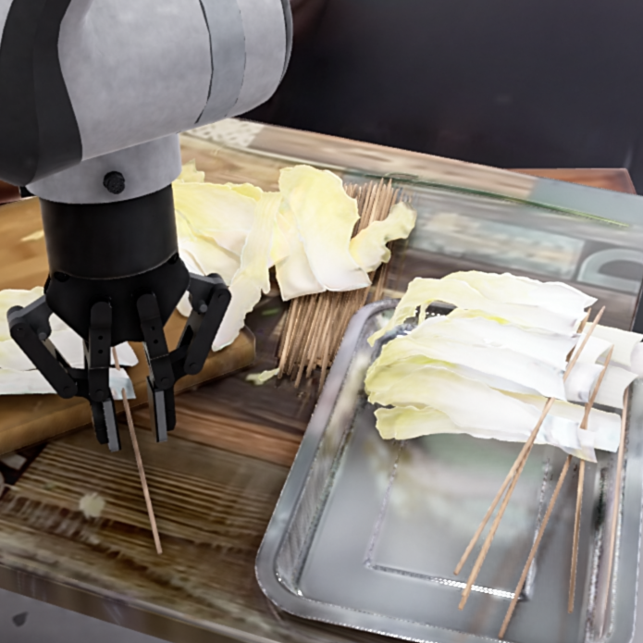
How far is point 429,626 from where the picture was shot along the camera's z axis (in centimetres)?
67.7

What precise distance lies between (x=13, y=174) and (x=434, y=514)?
1.155 ft

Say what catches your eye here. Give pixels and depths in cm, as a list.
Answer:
- cabbage leaves (500, 353): 77.3 cm
- long cabbage strip (252, 256): 93.0 cm
- loose yellow cabbage leaf (329, 213): 99.1 cm

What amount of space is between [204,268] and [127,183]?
0.817 ft

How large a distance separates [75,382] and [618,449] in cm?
34.3

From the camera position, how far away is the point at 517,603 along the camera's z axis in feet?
2.34

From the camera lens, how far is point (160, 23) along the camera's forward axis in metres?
0.54

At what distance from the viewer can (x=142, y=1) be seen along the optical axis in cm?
53.7

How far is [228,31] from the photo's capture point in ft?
1.85

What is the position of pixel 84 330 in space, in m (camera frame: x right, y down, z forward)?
(-0.138, 0.005, 0.731)

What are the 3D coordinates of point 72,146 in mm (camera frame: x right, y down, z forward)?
(-107, -75, 537)

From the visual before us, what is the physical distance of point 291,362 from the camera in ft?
2.85

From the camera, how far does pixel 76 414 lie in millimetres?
817

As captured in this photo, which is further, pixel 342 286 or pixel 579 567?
pixel 342 286

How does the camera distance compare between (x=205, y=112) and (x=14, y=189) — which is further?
(x=14, y=189)

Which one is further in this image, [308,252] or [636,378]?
[308,252]

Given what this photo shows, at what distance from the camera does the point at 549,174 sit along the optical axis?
63.44 inches

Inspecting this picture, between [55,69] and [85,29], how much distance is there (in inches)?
0.83
